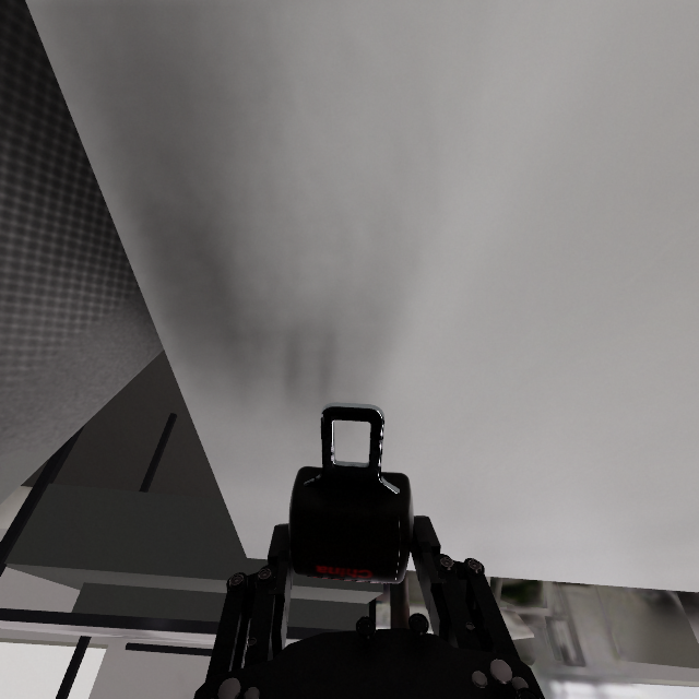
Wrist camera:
(1) How far away from the viewer does the black buckle near (x=350, y=499) sit? Roughly is fine.
Solution: About 14 centimetres.
(2) How far away from the viewer does pixel (x=526, y=540) sit? Roughly is fine.
Solution: About 42 centimetres.
(3) How far away from the viewer does pixel (x=321, y=358) sit? Roughly is fine.
Solution: About 18 centimetres.
(4) How far away from the viewer does pixel (x=588, y=475) sit? Roughly is fine.
Solution: About 27 centimetres.
(5) How far away from the viewer does pixel (x=512, y=172) sit? Roughly is fine.
Solution: About 11 centimetres.
(6) How far away from the viewer does pixel (x=273, y=430) sit? Roughly is fine.
Solution: About 24 centimetres.
(7) Depth check: which is nearer the camera, pixel (x=511, y=36) or pixel (x=293, y=314)?
Solution: Pixel (x=511, y=36).
(8) Measure the straight-line distance from pixel (x=511, y=36) to the black buckle near (x=350, y=499). Roughly is fine.
Solution: About 15 centimetres.
